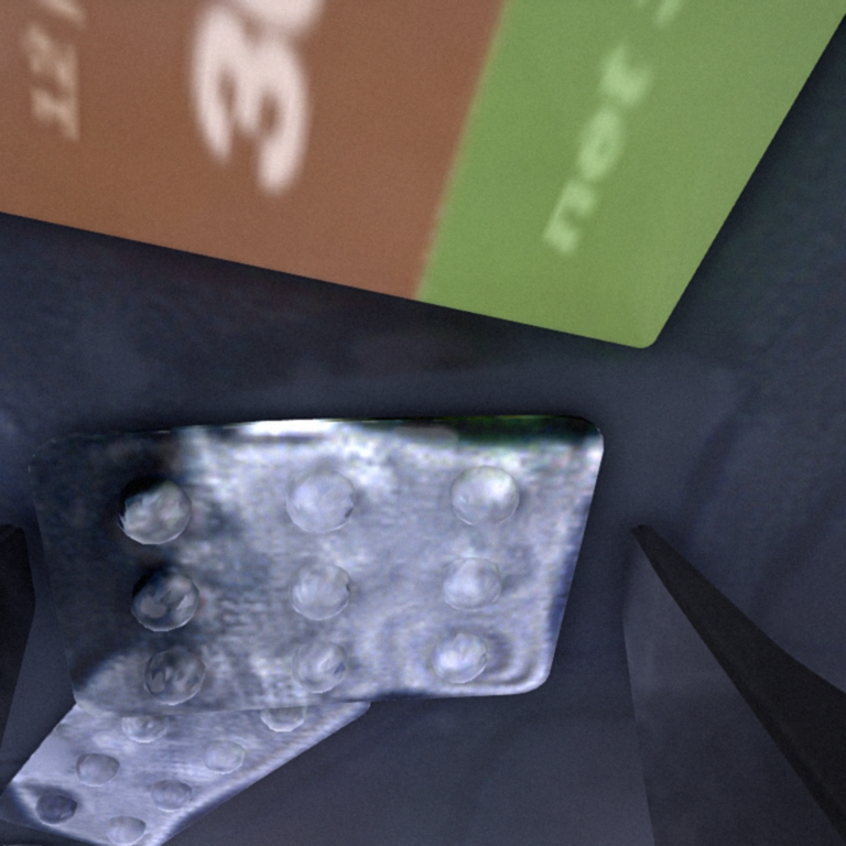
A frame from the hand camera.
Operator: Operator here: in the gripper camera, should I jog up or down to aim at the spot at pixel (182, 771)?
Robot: Down.
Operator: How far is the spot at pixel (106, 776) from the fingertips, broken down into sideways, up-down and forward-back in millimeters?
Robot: 42 mm left; 51 mm down; 22 mm forward.
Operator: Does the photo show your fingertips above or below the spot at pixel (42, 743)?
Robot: Above.
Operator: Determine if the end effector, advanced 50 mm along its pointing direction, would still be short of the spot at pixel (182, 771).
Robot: No.
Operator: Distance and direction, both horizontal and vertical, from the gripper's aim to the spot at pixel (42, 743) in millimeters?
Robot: 52 mm left; 44 mm down.
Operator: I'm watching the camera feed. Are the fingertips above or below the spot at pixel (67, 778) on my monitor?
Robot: Above.
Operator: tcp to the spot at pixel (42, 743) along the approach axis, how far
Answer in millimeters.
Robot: 22 mm.
